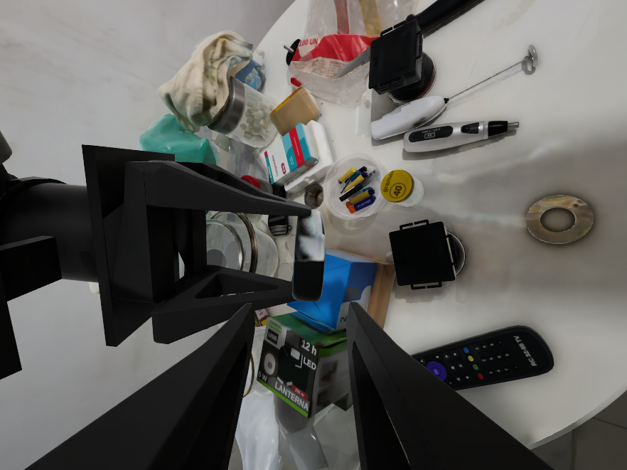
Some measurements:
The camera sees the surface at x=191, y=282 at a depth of 6 in.
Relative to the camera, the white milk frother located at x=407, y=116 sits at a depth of 14 in.
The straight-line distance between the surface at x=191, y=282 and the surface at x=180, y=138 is 18 in.
